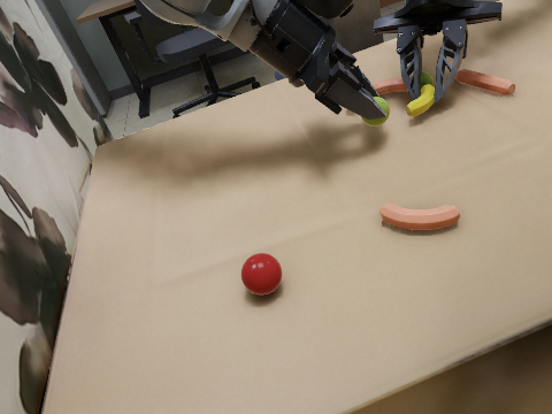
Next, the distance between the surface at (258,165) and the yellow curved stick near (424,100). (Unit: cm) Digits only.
21.7
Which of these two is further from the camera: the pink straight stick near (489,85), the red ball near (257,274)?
pink straight stick
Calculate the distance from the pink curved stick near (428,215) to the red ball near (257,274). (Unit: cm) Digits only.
15.2
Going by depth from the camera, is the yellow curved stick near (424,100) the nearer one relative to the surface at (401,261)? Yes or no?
No
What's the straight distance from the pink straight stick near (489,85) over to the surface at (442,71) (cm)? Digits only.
7.0
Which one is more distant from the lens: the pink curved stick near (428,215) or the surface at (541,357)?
pink curved stick near (428,215)
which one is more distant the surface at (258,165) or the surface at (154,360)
surface at (258,165)
